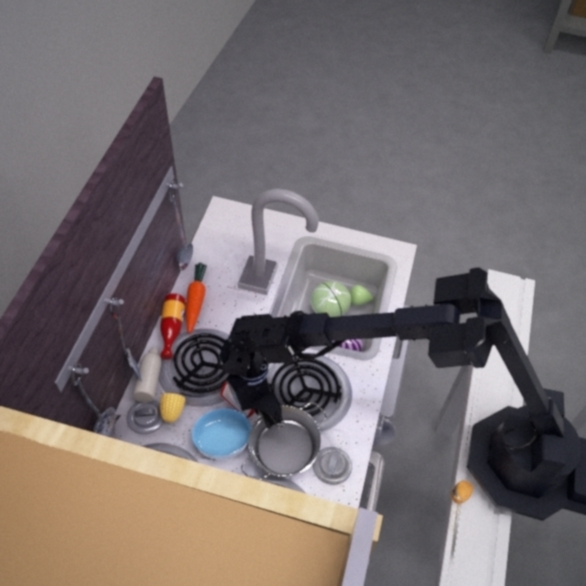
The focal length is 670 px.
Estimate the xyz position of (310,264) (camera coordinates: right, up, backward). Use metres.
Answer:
(0.032, 0.052, -1.215)

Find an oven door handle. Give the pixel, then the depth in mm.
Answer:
(376, 465), 1076 mm

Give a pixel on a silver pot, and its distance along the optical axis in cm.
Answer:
(296,444), 95.1 cm

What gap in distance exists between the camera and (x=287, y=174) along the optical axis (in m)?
2.05

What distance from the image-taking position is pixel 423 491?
1.48 meters

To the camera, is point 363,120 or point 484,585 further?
point 363,120

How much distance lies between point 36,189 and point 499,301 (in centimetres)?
120.8

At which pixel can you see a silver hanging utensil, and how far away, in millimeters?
(181, 255), 1103 millimeters

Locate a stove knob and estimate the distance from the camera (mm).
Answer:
(149,421), 960 mm

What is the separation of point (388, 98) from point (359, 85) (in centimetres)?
11.7

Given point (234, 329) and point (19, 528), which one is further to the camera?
point (234, 329)

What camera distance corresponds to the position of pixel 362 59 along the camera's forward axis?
2.41 meters

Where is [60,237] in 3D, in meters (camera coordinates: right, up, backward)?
(-0.243, 0.058, -0.702)

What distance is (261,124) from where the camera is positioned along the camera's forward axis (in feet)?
7.16

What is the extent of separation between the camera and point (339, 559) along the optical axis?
1.705 ft

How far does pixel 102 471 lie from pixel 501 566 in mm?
575

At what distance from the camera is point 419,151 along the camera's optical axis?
2133 mm

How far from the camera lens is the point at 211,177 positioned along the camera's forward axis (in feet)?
6.67

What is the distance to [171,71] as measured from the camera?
6.801 feet

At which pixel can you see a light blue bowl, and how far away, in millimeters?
[226, 427], 966 millimeters

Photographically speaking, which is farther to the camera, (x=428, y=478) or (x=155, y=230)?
(x=428, y=478)

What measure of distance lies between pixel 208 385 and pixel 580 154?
1660mm
